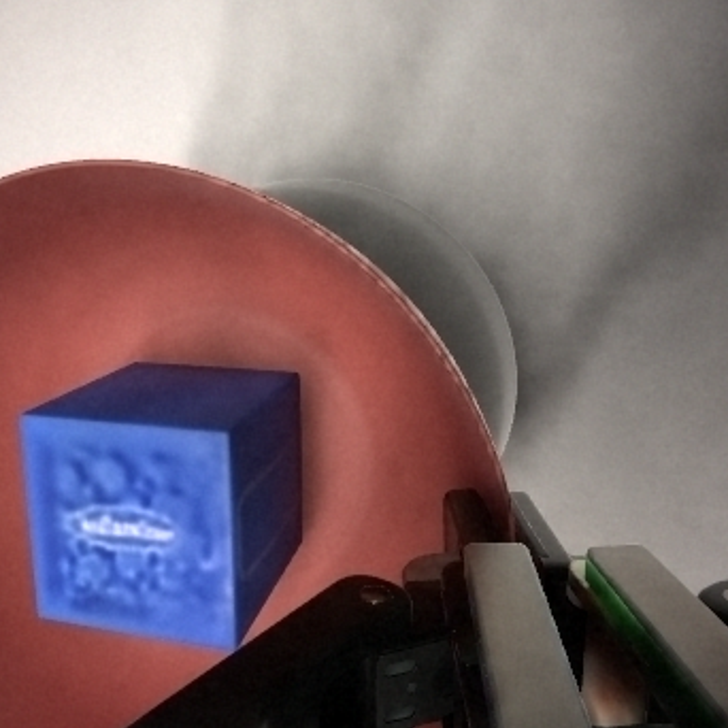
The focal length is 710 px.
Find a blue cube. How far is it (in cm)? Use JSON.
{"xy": [133, 526], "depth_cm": 16.8}
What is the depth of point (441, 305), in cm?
24.2
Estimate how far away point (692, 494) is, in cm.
27.4
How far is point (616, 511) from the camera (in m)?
0.283
